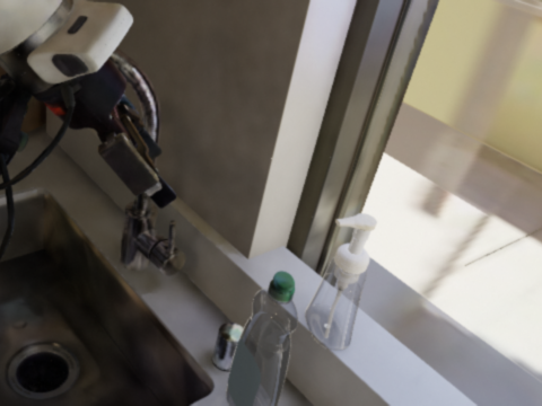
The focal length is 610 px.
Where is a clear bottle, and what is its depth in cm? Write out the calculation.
Position in the image: (334, 291)
Edges: (311, 298), (357, 309)
Apparent size = √((357 − 311)² + (309 − 298)²) = 47 px
True size ≈ 6.1 cm
Distance = focal length × true size ÷ apparent size = 610 × 6.1 ÷ 47 = 79.2 cm
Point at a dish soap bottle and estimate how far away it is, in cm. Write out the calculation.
Position in the image: (258, 377)
Edges: (237, 343), (290, 357)
Apparent size = √((290 − 237)² + (357 − 343)²) = 55 px
True size ≈ 7.1 cm
Distance = focal length × true size ÷ apparent size = 610 × 7.1 ÷ 55 = 78.7 cm
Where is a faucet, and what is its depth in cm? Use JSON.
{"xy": [137, 250], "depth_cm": 99.3}
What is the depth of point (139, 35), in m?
1.011
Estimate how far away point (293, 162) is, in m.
0.854
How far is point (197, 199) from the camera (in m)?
0.989
